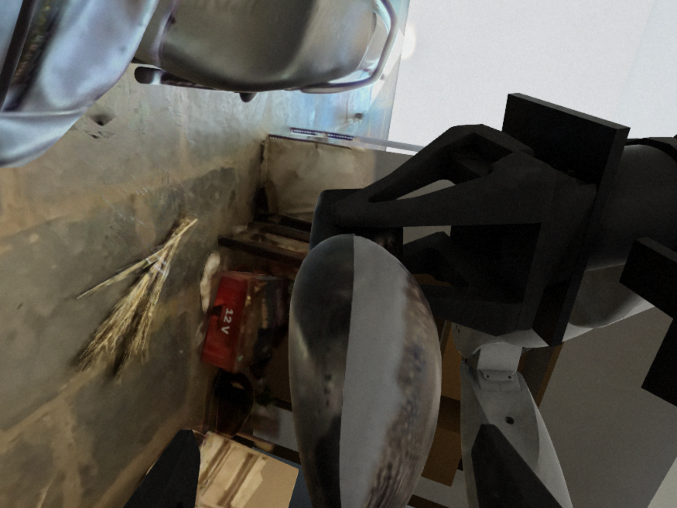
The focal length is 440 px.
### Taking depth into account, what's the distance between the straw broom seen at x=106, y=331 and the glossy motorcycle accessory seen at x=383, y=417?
about 1984 mm

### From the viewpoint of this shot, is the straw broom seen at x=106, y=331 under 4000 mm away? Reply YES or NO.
YES

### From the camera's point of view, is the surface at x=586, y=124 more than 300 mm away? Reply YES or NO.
NO

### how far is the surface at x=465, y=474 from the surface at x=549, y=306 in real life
about 426 mm

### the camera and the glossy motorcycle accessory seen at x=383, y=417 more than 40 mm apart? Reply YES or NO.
YES

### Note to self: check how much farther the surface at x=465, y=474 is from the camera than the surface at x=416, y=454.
about 452 mm

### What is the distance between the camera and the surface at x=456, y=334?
about 663 mm

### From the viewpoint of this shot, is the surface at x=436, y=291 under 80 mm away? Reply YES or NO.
NO

